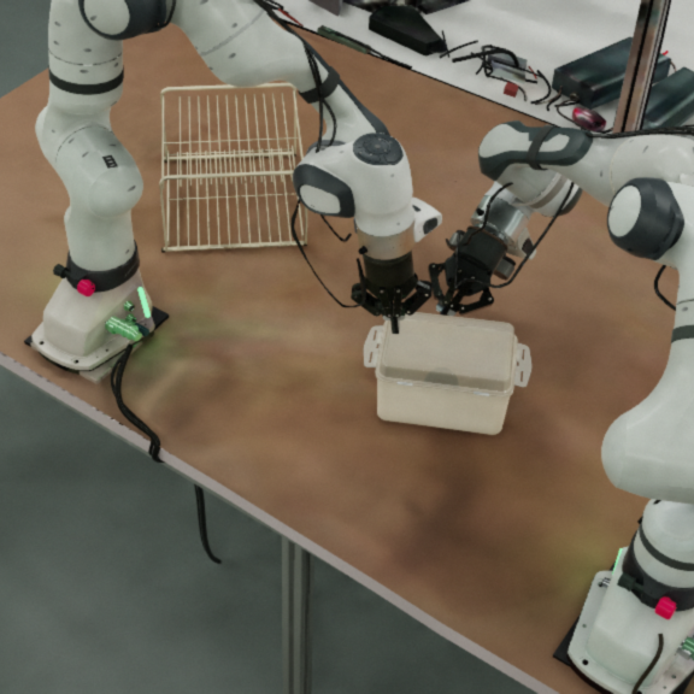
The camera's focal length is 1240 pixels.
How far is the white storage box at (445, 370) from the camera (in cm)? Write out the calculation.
Physical size ≈ 18.4 cm
Opposite edges: (438, 427), (452, 315)
Apparent size = √((452 − 438)² + (427 − 315)²) = 113 px
Distance from the camera = focal length × physical size ÷ apparent size = 1240 × 18.4 ÷ 113 = 201.9 cm
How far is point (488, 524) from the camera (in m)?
1.90
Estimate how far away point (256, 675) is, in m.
2.53
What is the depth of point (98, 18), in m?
1.69
